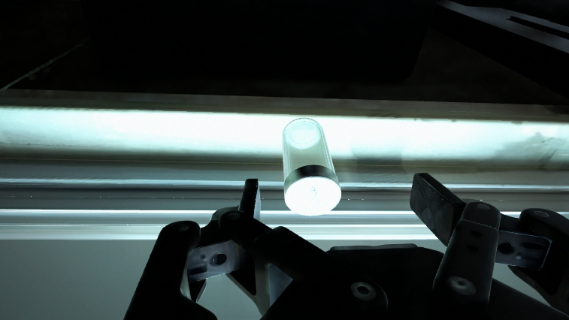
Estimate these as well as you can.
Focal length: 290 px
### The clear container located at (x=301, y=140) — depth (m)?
about 0.245 metres

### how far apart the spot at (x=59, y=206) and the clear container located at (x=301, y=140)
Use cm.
about 23.8 centimetres

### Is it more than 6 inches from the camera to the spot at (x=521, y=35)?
yes

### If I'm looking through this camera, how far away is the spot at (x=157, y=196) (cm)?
about 28.9 centimetres

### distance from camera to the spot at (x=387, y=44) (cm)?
about 42.8 centimetres

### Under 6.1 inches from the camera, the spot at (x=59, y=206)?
no

